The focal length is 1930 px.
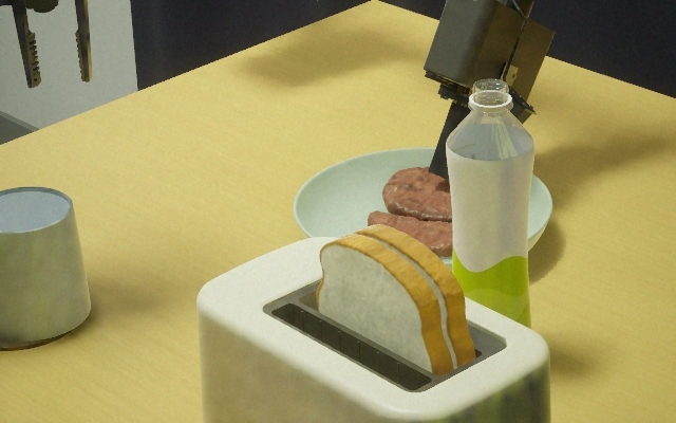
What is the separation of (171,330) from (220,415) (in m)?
0.290

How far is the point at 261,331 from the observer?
1175 millimetres

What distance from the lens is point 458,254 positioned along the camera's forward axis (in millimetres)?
1424

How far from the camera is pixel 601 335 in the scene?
1486mm

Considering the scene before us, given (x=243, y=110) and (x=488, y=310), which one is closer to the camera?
(x=488, y=310)

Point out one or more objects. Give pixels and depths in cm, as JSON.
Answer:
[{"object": "brown round coaster", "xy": [12, 347], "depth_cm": 149.3}, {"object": "tea bottle", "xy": [482, 183], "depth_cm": 138.0}, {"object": "toast slice", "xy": [356, 286], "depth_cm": 116.5}]

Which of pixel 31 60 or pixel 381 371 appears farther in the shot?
pixel 31 60

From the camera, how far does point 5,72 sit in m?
3.513

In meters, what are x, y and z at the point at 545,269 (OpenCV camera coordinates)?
(0.170, 0.047, 1.582)

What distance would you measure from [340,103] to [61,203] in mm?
441

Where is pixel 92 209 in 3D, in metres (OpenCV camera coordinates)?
(-0.216, -0.001, 1.705)

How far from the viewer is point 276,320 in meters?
1.186

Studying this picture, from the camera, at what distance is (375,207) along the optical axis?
1678 mm

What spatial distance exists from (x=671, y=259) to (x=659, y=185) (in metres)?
0.136

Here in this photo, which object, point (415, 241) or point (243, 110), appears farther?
point (243, 110)

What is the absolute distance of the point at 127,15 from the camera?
10.412ft

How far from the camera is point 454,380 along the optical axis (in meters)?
1.119

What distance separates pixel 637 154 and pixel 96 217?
1.620 ft
